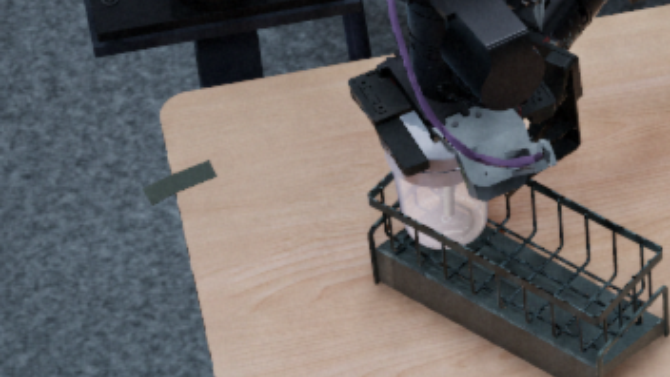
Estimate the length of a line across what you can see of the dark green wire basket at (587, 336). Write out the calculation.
Physical size ~ 13.2 cm
Edge pixels: (479, 335), (557, 192)
Size in pixels = sqrt((557 - 479)**2 + (335 - 192)**2) = 163 px
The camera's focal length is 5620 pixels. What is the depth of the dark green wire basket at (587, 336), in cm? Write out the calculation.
Distance from the camera = focal length * physical size / size in pixels = 5620 * 13.2 / 163 = 455.1 cm
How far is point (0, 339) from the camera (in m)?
5.278
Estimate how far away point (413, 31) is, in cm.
423.3
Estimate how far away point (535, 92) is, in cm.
430.3
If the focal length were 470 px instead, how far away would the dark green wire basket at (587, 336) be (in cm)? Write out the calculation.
Distance from the camera = focal length * physical size / size in pixels = 470 * 13.2 / 163 = 38.1 cm
